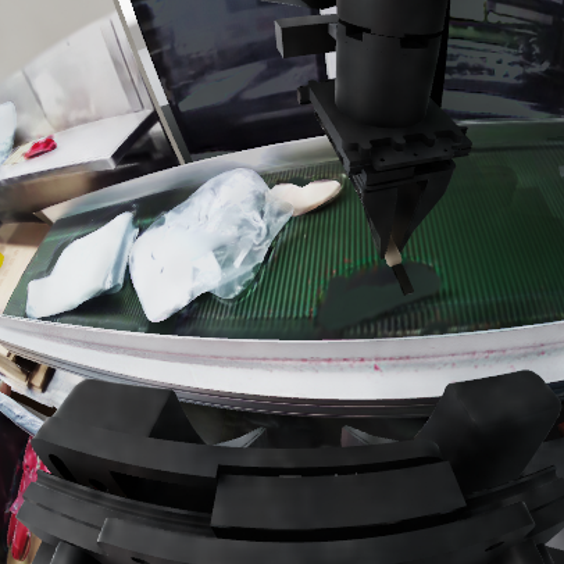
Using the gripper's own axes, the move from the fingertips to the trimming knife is 7 centimeters right, 5 centimeters up and 11 centimeters forward.
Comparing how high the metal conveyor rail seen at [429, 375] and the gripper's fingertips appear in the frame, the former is higher.
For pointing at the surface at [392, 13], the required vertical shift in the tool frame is up.
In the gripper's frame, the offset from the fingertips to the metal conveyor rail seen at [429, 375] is 11 centimeters right, 5 centimeters down and 10 centimeters forward.
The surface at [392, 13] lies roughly 20 centimeters from the fingertips.
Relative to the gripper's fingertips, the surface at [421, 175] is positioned 7 centimeters right, 11 centimeters up and 7 centimeters forward.
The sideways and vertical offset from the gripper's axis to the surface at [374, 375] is 6 centimeters right and 6 centimeters down.
